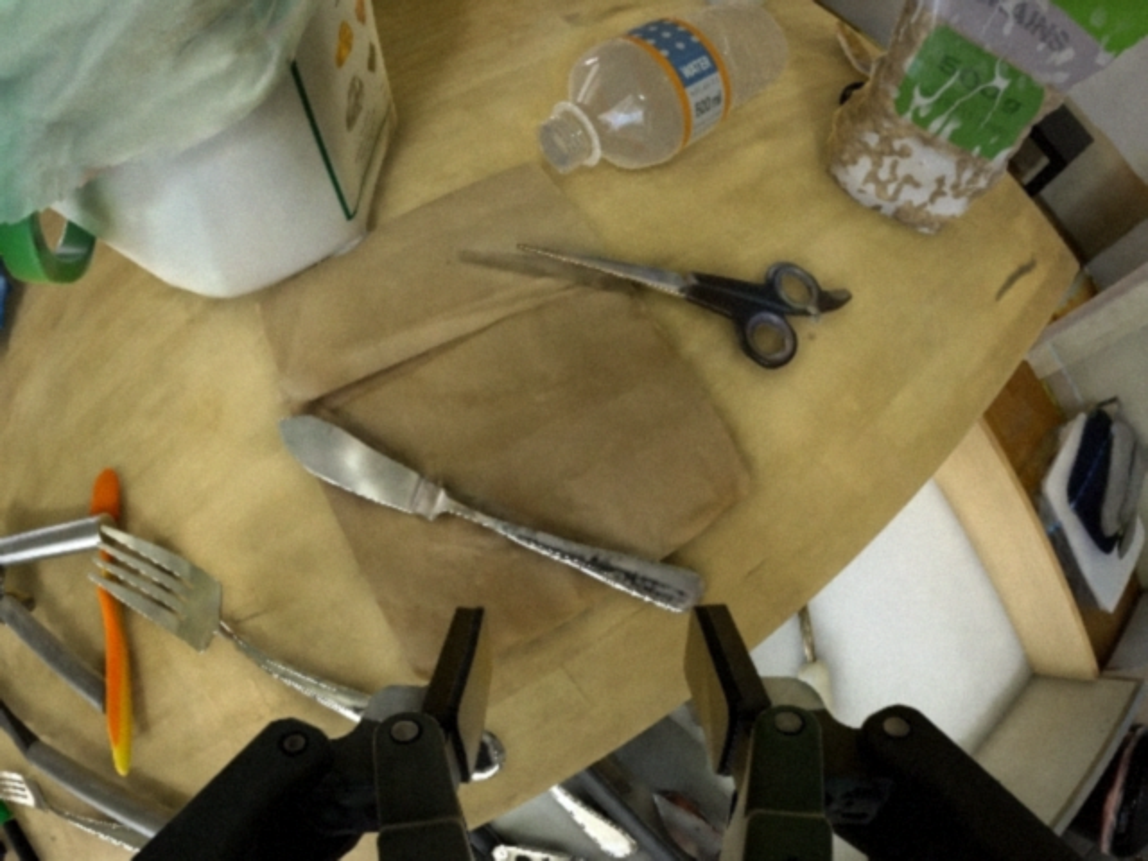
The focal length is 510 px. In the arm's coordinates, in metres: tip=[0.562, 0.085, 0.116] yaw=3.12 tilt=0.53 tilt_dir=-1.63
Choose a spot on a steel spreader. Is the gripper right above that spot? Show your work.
Steel spreader: pixel (657, 585)
Where the gripper would land: (579, 606)
Offset right in the image ≈ 0.032 m
Offset up in the image ≈ 0.008 m
Image right, in the arm's axes = (cos(yaw), sin(yaw)) = (cos(3.12), sin(3.12)) = (-1.000, 0.022)
Image up, in the arm's axes = (-sin(yaw), cos(yaw)) = (-0.022, -1.000)
Move = offset right × image right + offset up × image up = 0.032 × (-1.000, 0.022) + 0.008 × (-0.022, -1.000) = (-0.032, -0.007) m
Goal = tip + move = (0.562, 0.085) + (-0.032, -0.007) = (0.530, 0.078) m
Distance to move = √((-0.032)² + (-0.007)²) = 0.033 m
Lined up (within 0.02 m)? 0.033 ≥ 0.02, so no
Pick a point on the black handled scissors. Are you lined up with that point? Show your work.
Black handled scissors: pixel (741, 296)
Where the gripper would land: (579, 606)
Offset right in the image ≈ 0.078 m
Offset up in the image ≈ 0.138 m
Image right, in the arm's axes = (cos(yaw), sin(yaw)) = (cos(3.12), sin(3.12)) = (-1.000, 0.022)
Image up, in the arm's axes = (-sin(yaw), cos(yaw)) = (-0.022, -1.000)
Move = offset right × image right + offset up × image up = 0.078 × (-1.000, 0.022) + 0.138 × (-0.022, -1.000) = (-0.081, -0.136) m
Goal = tip + move = (0.562, 0.085) + (-0.081, -0.136) = (0.481, -0.051) m
Distance to move = √((-0.081)² + (-0.136)²) = 0.158 m
Lined up (within 0.02 m)? 0.158 ≥ 0.02, so no
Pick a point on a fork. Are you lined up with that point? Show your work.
Fork: pixel (210, 623)
Where the gripper would land: (579, 606)
Offset right in the image ≈ -0.174 m
Offset up in the image ≈ -0.022 m
Image right, in the arm's axes = (cos(yaw), sin(yaw)) = (cos(3.12), sin(3.12)) = (-1.000, 0.022)
Image up, in the arm's axes = (-sin(yaw), cos(yaw)) = (-0.022, -1.000)
Move = offset right × image right + offset up × image up = -0.174 × (-1.000, 0.022) + (-0.022) × (-0.022, -1.000) = (0.174, 0.018) m
Goal = tip + move = (0.562, 0.085) + (0.174, 0.018) = (0.736, 0.103) m
Distance to move = √(0.174² + 0.018²) = 0.175 m
Lined up (within 0.02 m)? 0.175 ≥ 0.02, so no
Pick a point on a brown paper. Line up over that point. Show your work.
Brown paper: pixel (427, 366)
Where the gripper would land: (579, 606)
Offset right in the image ≈ -0.066 m
Offset up in the image ≈ 0.102 m
Image right, in the arm's axes = (cos(yaw), sin(yaw)) = (cos(3.12), sin(3.12)) = (-1.000, 0.022)
Image up, in the arm's axes = (-sin(yaw), cos(yaw)) = (-0.022, -1.000)
Move = offset right × image right + offset up × image up = -0.066 × (-1.000, 0.022) + 0.102 × (-0.022, -1.000) = (0.064, -0.103) m
Goal = tip + move = (0.562, 0.085) + (0.064, -0.103) = (0.626, -0.018) m
Distance to move = √(0.064² + (-0.103)²) = 0.121 m
Already lined up (within 0.02 m)? 0.121 ≥ 0.02, so no
